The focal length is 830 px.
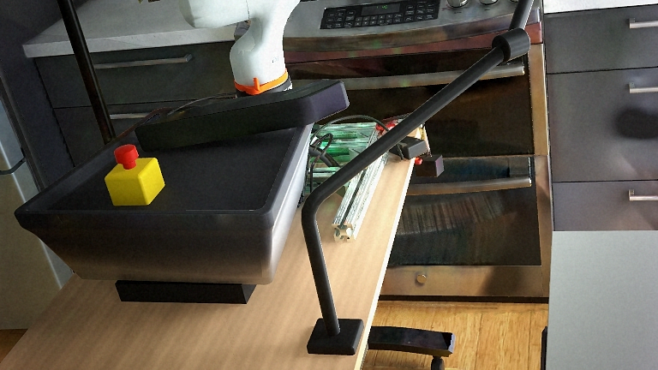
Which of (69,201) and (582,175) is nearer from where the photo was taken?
(69,201)

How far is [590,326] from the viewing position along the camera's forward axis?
93.5 cm

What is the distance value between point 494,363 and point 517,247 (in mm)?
320

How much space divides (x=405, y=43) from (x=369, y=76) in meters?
0.173

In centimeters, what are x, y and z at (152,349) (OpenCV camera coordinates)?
(-28.3, 26.2, 132.2)

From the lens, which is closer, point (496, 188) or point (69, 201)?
point (69, 201)

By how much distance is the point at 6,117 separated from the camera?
231.8 cm

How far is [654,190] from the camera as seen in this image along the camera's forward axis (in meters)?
2.138

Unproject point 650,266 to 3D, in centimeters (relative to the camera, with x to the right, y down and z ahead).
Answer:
(39.2, 10.0, 100.7)

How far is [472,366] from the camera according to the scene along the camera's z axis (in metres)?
2.205

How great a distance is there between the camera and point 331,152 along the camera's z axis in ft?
5.802

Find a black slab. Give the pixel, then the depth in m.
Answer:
(242, 111), 1.483 m

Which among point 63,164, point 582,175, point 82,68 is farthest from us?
point 63,164

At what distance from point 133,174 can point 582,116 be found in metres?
1.207

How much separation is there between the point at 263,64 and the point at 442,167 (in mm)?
451

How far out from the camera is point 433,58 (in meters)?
2.033

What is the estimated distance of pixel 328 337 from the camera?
1244 mm

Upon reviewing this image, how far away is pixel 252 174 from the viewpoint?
1.411 m
